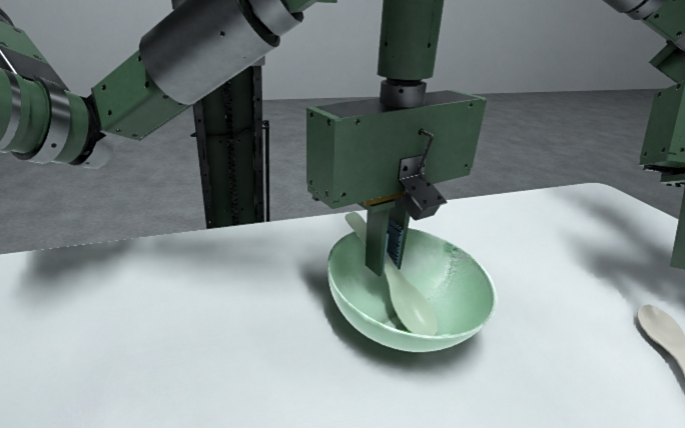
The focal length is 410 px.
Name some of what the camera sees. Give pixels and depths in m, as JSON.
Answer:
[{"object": "beige spoon", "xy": [668, 326], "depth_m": 0.443}, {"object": "green spoon", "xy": [420, 311], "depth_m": 0.401}]

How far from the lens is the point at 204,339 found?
0.371m

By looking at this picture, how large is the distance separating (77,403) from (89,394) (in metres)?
0.010

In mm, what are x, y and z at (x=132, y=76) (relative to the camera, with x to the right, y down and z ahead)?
(-170, -109, 327)

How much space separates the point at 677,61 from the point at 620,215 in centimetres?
25.4

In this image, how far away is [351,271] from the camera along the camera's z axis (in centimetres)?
44.4

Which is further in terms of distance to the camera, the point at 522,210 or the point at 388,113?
the point at 522,210

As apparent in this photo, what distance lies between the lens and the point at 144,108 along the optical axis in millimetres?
329

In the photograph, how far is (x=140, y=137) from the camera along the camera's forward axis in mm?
367

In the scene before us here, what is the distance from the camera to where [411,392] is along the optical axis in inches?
13.66

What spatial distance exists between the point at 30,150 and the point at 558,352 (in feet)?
1.652

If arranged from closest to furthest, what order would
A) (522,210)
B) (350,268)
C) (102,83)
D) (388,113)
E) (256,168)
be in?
(388,113)
(102,83)
(350,268)
(522,210)
(256,168)

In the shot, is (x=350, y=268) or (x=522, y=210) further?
(x=522, y=210)

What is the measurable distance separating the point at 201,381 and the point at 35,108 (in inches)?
9.96

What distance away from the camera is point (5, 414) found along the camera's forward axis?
0.287 meters

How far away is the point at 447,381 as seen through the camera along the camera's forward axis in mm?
361

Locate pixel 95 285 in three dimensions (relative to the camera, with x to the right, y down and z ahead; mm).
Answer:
(-266, 77, 417)

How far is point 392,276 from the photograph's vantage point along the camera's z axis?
1.333 feet
